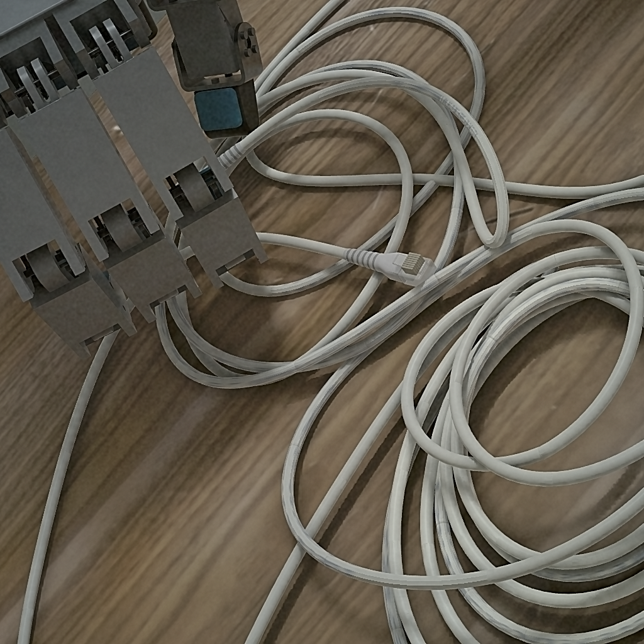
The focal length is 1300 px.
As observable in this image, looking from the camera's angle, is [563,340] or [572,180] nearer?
[563,340]

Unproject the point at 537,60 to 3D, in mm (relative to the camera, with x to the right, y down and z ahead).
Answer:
(98, -119, 593)

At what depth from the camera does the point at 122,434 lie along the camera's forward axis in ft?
1.95

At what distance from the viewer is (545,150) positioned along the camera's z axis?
56.5 cm

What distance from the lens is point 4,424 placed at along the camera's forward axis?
633mm

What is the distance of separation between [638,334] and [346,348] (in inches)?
5.32

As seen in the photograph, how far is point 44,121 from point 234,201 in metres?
0.08

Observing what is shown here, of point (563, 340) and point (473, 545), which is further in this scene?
point (563, 340)

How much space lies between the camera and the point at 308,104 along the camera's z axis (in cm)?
59.2

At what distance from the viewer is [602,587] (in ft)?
1.50

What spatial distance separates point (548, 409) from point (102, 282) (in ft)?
0.61

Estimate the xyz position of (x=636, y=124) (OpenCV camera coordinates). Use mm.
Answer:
(132, -83, 550)

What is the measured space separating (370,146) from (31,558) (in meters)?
0.24

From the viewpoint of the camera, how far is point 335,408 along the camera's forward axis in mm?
548

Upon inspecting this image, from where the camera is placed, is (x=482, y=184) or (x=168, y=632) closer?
(x=168, y=632)

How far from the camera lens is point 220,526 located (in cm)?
54.5

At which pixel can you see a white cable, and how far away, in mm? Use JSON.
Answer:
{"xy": [40, 545], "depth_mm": 576}

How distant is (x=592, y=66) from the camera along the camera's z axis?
0.58 m
